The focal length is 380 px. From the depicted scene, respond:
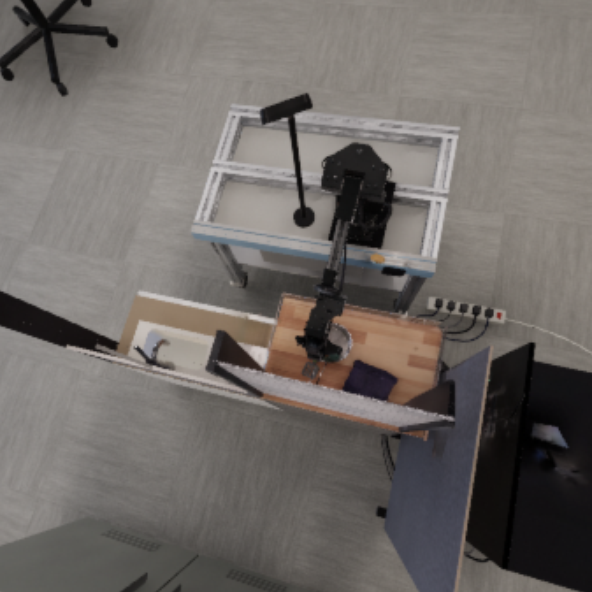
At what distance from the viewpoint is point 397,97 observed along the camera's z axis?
1841 mm

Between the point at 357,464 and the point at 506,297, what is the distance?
2.730 ft

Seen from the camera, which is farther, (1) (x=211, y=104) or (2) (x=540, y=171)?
(1) (x=211, y=104)

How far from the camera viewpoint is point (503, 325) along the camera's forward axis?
1427mm

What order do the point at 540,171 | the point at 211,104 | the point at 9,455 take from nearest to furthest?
1. the point at 9,455
2. the point at 540,171
3. the point at 211,104

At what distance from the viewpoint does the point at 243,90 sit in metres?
1.944

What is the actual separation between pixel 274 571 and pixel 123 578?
1.692 ft

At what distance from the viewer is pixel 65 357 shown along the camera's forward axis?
60.50 inches

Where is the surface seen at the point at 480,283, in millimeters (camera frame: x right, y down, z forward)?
(694, -23, 1494)

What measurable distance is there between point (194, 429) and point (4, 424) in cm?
80.3

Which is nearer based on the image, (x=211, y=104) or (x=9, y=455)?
(x=9, y=455)

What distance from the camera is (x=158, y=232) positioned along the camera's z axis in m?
1.709

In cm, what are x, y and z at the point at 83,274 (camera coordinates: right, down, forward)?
(-93.9, -6.9, 166.9)

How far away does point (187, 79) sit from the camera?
6.572 feet

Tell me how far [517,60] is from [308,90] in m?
0.909

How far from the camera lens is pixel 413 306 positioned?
4.870ft

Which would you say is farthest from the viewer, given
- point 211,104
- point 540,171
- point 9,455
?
point 211,104

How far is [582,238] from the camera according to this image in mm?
1524

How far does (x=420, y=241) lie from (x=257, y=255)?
0.589m

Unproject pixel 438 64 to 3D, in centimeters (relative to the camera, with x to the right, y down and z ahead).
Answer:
(62.4, -99.7, 188.4)

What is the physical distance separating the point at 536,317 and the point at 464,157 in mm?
722

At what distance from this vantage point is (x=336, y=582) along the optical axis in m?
1.158
